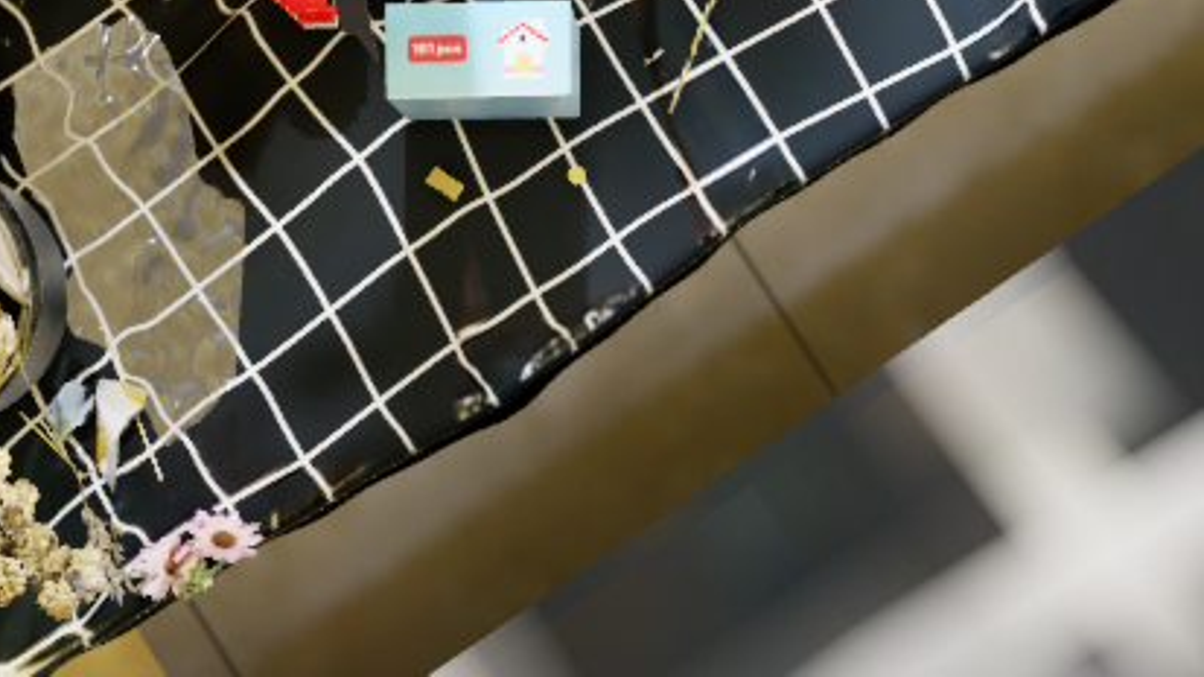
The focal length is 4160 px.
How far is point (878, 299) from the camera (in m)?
2.576
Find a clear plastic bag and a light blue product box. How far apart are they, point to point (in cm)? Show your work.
Clear plastic bag: at (94, 109), depth ≈ 184.3 cm
Light blue product box: at (494, 51), depth ≈ 175.2 cm
Gap across the image ≈ 17.8 cm
Depth gap = 184.3 − 175.2 = 9.1 cm
Straight-line distance = √(gap across the image² + depth gap²) = √(17.8² + 9.1²) = 20.0 cm
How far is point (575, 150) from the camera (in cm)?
185.5
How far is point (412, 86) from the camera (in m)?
1.754
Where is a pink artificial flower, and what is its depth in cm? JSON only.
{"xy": [188, 570], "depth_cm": 181.4}
